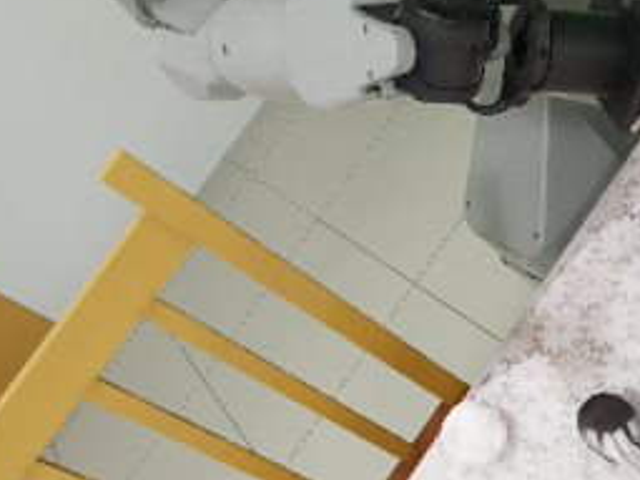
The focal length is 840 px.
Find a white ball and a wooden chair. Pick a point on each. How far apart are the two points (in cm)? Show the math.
White ball: at (460, 433), depth ~ 57.3 cm
Wooden chair: at (61, 368), depth ~ 82.9 cm
Gap in the image plane ~ 37.6 cm
Depth gap = 82.9 - 57.3 = 25.6 cm
Total distance = sqrt(gap in the image plane**2 + depth gap**2) = sqrt(37.6**2 + 25.6**2) = 45.5 cm
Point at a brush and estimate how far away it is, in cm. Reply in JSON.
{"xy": [601, 420], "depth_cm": 51.0}
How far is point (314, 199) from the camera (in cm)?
251.4
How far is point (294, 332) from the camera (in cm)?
221.5
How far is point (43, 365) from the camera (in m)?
0.820
